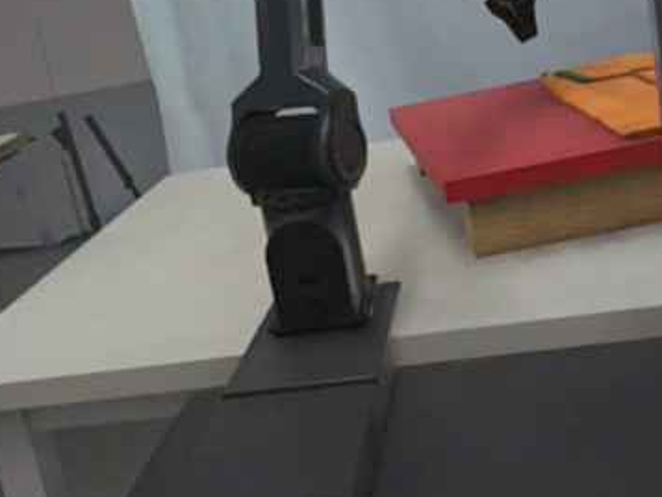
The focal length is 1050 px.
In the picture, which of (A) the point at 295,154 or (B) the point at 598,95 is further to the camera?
(B) the point at 598,95

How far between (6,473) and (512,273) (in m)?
0.478

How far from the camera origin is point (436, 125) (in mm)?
1133

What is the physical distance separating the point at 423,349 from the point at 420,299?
0.075 meters

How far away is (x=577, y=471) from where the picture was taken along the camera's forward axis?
597mm

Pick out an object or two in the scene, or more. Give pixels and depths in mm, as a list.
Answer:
- red rectangular slab (590, 178): 911 mm

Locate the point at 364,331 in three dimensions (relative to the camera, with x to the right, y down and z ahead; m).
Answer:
(0.025, 0.061, 0.781)

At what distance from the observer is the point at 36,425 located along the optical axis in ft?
3.018

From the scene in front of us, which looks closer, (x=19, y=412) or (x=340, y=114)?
(x=340, y=114)

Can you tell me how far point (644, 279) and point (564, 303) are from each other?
2.69 inches

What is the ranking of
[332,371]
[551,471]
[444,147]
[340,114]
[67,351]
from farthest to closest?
[444,147] > [67,351] > [340,114] > [332,371] > [551,471]

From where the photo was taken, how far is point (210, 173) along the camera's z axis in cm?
153.9

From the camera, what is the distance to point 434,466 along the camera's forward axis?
24.92 inches

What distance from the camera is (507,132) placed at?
1026 mm

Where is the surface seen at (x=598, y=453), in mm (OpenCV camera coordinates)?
(154, 118, 612)

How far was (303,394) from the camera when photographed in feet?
2.314

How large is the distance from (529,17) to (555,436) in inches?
25.03

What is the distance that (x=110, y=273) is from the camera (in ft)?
3.650
